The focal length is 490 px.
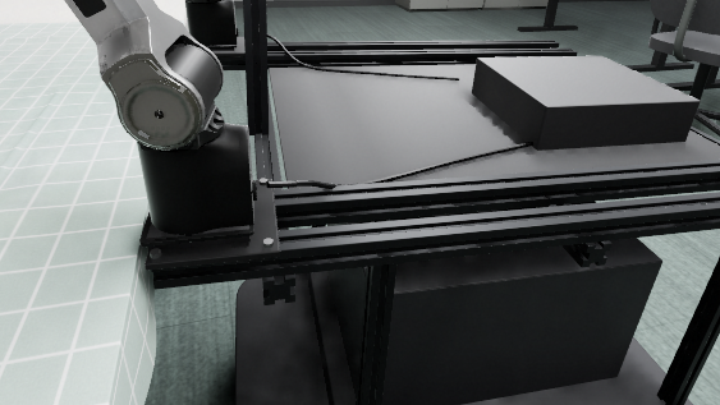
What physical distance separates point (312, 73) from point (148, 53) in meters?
0.624

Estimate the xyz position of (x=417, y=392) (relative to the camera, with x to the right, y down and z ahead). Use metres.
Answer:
(0.094, 0.301, 0.886)

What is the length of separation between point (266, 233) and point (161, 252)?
90 millimetres

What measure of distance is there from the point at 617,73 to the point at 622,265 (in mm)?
318

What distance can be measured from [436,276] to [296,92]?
0.387 m

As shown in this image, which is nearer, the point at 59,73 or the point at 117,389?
the point at 117,389

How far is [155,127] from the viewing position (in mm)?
358

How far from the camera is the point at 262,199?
50.5cm

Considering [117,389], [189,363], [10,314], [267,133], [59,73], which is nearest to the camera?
[117,389]

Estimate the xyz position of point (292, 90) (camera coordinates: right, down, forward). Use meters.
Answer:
(-0.123, -0.212, 0.851)

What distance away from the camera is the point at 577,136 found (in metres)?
0.704

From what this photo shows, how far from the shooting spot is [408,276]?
0.775 metres

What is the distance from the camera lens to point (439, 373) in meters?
0.871

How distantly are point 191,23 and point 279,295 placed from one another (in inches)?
25.27

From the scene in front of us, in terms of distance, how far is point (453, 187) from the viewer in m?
0.563

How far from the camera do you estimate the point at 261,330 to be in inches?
43.81

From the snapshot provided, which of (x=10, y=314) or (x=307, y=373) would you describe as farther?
(x=307, y=373)

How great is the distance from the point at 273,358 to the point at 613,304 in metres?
0.647

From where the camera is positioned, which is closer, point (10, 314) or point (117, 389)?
point (117, 389)

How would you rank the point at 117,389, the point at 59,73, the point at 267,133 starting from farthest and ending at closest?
the point at 59,73, the point at 267,133, the point at 117,389

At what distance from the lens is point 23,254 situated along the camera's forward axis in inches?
16.71

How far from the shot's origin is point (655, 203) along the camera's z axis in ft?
1.836

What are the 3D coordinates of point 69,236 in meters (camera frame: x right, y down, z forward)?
(-0.260, 0.024, 0.447)
